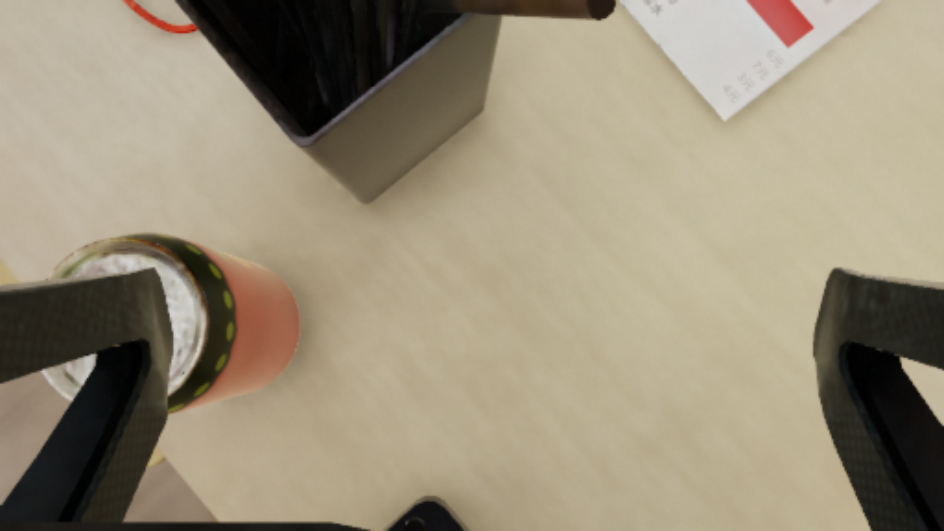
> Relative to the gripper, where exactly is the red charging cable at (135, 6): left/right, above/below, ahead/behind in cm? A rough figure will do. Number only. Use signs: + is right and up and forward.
[-17, 2, 27]
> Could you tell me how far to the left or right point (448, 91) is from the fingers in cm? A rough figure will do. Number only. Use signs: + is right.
-1
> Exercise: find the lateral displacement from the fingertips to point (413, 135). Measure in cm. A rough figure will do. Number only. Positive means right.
-3
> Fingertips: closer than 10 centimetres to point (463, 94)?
No.
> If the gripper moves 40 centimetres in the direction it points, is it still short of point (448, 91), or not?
No.
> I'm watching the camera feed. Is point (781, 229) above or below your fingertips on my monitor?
Above.
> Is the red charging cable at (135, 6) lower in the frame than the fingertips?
No.
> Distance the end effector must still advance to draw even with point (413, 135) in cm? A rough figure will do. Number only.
20
